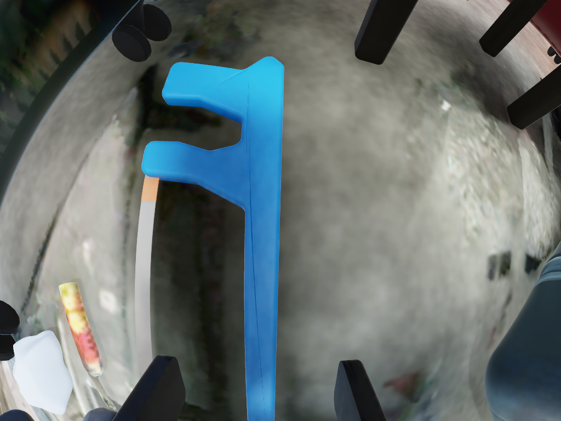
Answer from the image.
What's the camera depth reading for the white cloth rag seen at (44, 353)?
~4.5 inches.
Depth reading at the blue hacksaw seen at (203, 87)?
~7.1 inches.
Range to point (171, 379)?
~2.4 inches.
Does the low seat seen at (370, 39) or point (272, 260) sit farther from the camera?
The low seat seen at (370, 39).
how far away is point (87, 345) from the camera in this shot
~5.1 inches.
